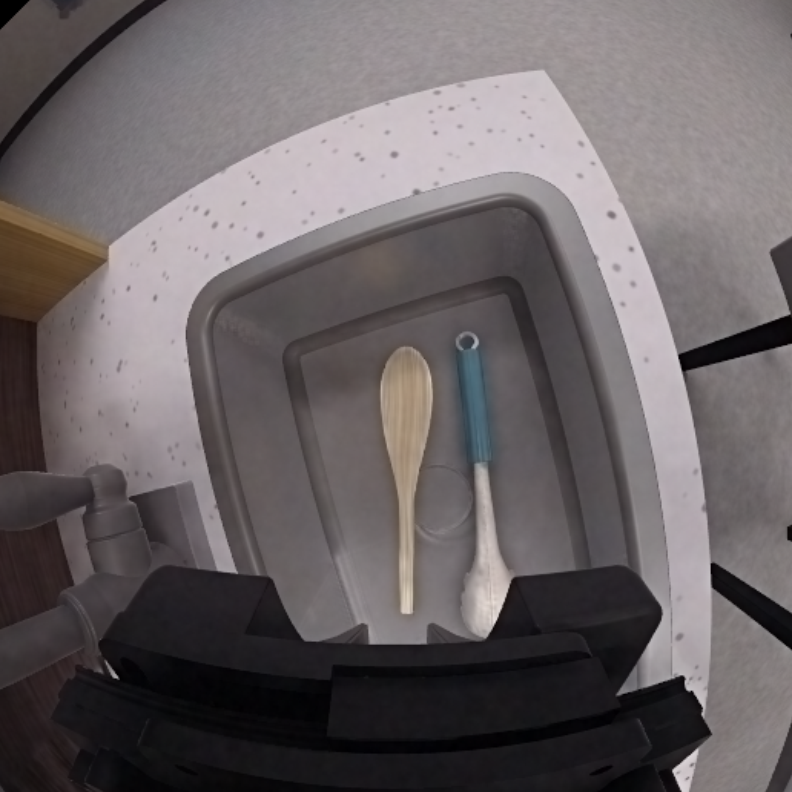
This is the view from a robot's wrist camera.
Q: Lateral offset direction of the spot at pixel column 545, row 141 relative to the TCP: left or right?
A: right
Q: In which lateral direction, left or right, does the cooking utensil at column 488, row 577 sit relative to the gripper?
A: right
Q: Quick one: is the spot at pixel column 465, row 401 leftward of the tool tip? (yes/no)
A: no
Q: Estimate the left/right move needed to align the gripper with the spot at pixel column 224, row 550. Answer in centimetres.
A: 8.3 left
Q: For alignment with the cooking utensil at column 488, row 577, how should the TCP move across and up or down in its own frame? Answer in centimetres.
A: 4.7 right, then 1.3 down
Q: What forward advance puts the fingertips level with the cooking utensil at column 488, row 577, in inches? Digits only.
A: 1.8
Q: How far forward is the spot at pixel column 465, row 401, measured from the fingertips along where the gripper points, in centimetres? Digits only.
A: 8.7
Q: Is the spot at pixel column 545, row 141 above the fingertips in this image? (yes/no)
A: yes
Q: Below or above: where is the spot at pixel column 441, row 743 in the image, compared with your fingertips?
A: below
